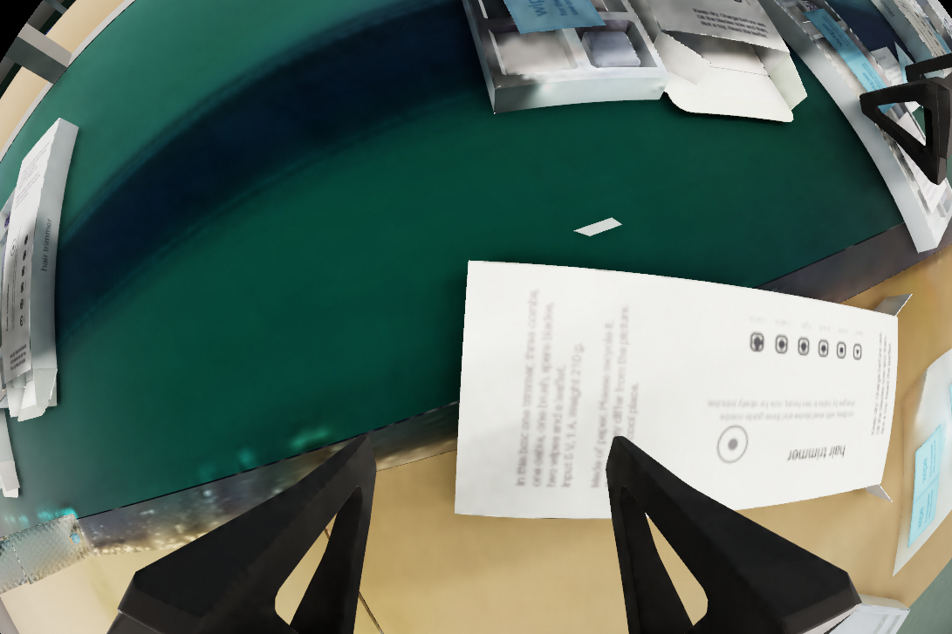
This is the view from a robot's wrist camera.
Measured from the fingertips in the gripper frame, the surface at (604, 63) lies 6.2 centimetres to the right, 13.2 centimetres up and 14.3 centimetres forward.
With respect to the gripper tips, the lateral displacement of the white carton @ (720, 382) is 10.0 centimetres to the right.
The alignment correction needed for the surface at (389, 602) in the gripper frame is 5.8 centimetres to the left and 13.9 centimetres down.
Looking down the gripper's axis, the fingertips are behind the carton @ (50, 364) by 7.6 centimetres.
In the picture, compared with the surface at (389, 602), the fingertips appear higher.
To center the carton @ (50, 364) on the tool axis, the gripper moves 39.7 centimetres to the left and 2.5 centimetres down.
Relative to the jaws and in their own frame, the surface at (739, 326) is 11.1 centimetres to the right, 1.5 centimetres up and 5.5 centimetres forward.
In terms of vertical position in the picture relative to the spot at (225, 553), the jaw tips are further up.
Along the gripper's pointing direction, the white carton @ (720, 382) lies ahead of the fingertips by 4.3 centimetres.
